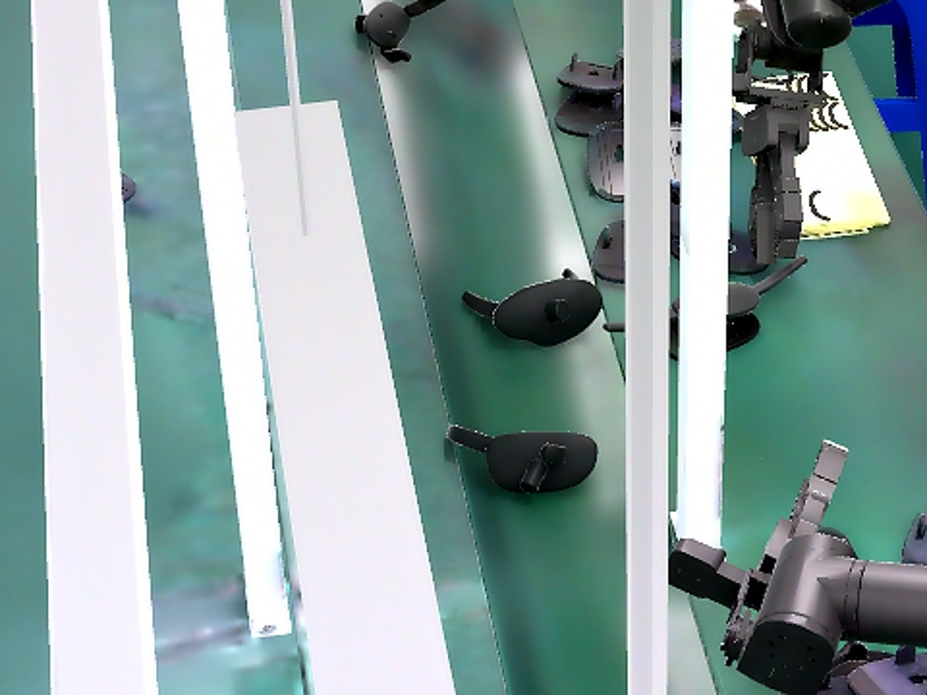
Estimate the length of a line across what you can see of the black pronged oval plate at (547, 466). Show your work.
Real size ≈ 6.7 cm
Edge pixels: (519, 492), (523, 432)
Size in pixels = √((523 - 519)² + (492 - 432)²) = 60 px
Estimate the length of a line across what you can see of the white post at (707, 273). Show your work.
Real size ≈ 4.9 cm
Edge pixels: (679, 273), (727, 274)
Size in pixels = √((727 - 679)² + (274 - 273)²) = 48 px
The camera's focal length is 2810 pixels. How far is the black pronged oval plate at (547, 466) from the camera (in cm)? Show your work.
Distance = focal length · real size / size in pixels = 2810 · 6.7 / 60 = 313.8 cm
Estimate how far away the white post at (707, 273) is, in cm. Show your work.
Distance = focal length · real size / size in pixels = 2810 · 4.9 / 48 = 286.9 cm
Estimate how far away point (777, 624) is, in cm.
251.0
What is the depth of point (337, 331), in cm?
144.6
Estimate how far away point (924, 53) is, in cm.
463.6
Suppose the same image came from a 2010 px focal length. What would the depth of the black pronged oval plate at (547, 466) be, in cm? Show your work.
Distance = focal length · real size / size in pixels = 2010 · 6.7 / 60 = 224.4 cm
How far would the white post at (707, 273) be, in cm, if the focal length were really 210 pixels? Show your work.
Distance = focal length · real size / size in pixels = 210 · 4.9 / 48 = 21.4 cm
